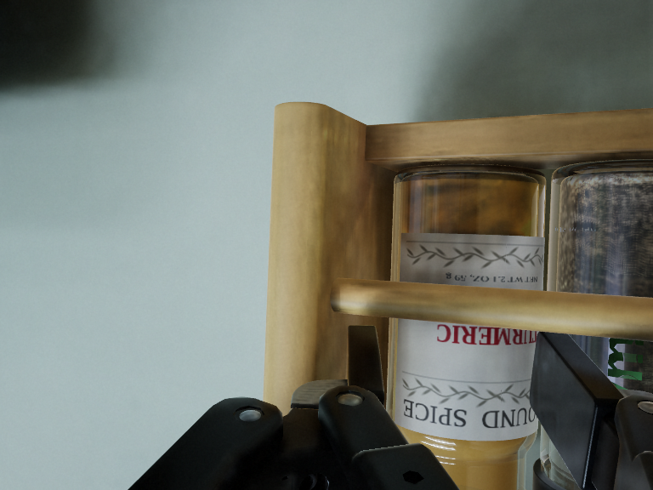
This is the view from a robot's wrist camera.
<question>How much should the claw move across and up or down to aim at the spot at pixel <426, 376> (centimeters)?</question>
<answer>0.5 cm to the left, 0.9 cm down</answer>
<question>Along the direction of approach, how far does the spot at pixel <239, 312> lie ahead of the tips (centimeters)?</question>
<answer>11.5 cm</answer>
<question>Tell me which way, left or right, the TCP should go for the spot at pixel <42, 270>.</question>
<answer>left</answer>
<question>Along the gripper's pointing direction, would the spot at pixel <42, 270> lie beyond a 8.9 cm advance? Write 1 for yes and 0 for no.</question>
<answer>1</answer>
<question>what's the forward distance to the spot at pixel <426, 376> from the fingertips along the approach axis
Report lengths in centimeters.</question>
<answer>0.9 cm</answer>
